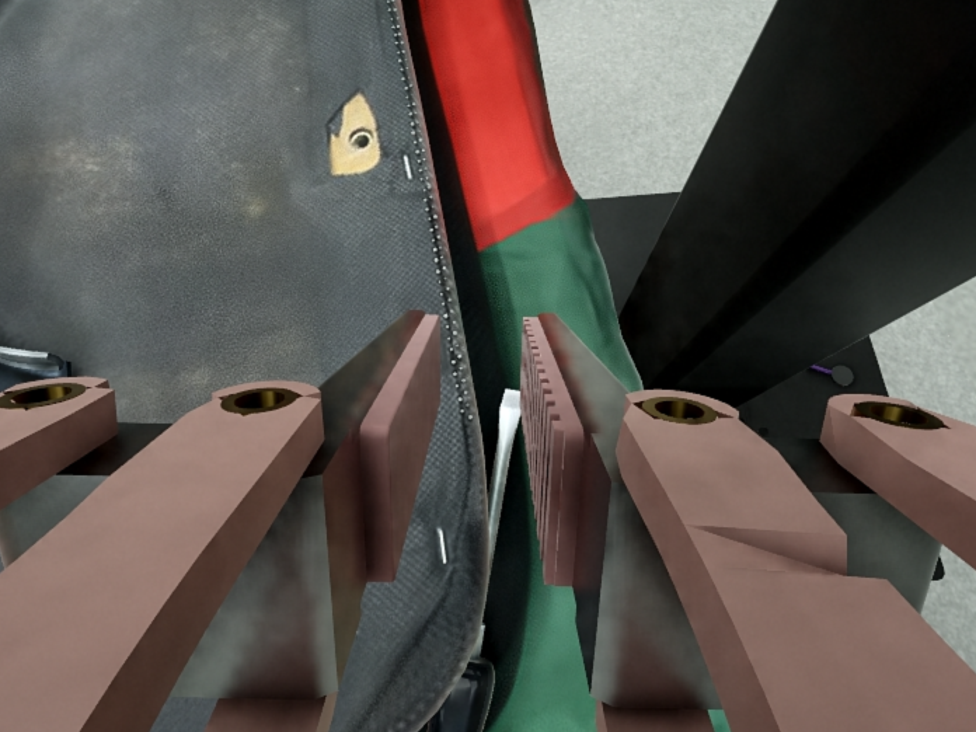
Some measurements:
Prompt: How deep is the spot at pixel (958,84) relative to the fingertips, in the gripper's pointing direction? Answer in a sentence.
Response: Ignoring sideways offset, the spot at pixel (958,84) is ahead of the fingertips along the gripper's pointing direction by 3.7 inches.

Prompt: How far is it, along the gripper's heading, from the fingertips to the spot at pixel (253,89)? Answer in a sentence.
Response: Along the gripper's pointing direction, the spot at pixel (253,89) lies ahead of the fingertips by 5.1 inches.

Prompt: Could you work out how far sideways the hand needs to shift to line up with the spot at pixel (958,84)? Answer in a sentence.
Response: The side offset from the fingertips to the spot at pixel (958,84) works out to 6.3 inches to the right.

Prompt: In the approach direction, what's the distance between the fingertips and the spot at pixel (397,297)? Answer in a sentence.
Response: Looking down the gripper's axis, the fingertips are behind the spot at pixel (397,297) by 3.0 inches.

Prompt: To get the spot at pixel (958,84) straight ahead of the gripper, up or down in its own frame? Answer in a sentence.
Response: To aim directly at the spot at pixel (958,84), the end effector must shift, in its own frame, up.

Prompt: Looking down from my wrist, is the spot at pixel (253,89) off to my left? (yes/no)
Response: yes

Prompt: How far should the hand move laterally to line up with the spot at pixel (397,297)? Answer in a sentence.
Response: The off-center distance of the spot at pixel (397,297) from the gripper centerline is 1.2 inches to the left.

